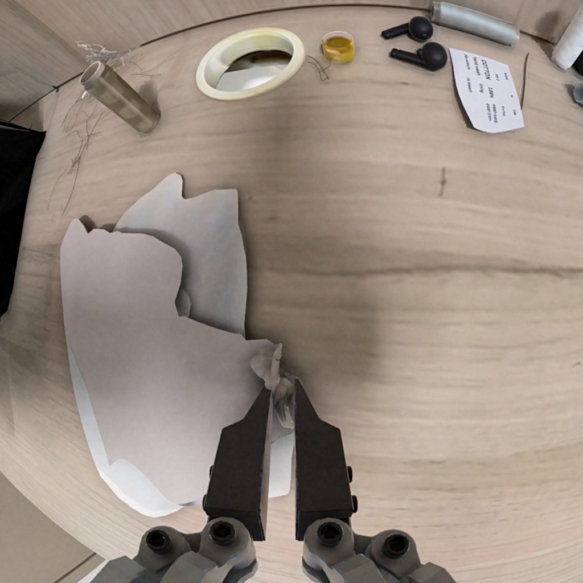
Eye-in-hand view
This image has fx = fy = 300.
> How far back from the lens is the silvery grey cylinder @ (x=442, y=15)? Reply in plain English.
The camera sees the silvery grey cylinder @ (x=442, y=15) at a depth of 11.4 centimeters.
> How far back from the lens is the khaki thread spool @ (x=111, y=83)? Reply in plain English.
The camera sees the khaki thread spool @ (x=111, y=83) at a depth of 11.0 centimeters.
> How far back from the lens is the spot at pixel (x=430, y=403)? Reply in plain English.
The camera sees the spot at pixel (x=430, y=403) at a depth of 11.7 centimeters.
